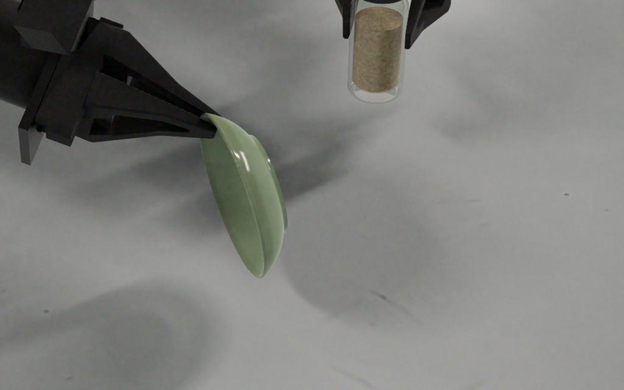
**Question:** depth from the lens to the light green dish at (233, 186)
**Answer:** 31.9 inches.

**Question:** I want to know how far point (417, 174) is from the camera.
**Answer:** 36.5 inches.

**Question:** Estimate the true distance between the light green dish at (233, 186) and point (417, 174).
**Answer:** 6.6 inches.

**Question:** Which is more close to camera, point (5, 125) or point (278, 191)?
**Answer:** Point (278, 191).

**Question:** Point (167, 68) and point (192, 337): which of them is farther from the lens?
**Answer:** Point (167, 68).

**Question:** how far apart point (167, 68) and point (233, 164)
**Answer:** 9.8 inches.

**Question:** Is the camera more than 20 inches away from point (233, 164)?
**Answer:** Yes.

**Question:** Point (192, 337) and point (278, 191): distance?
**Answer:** 4.3 inches.

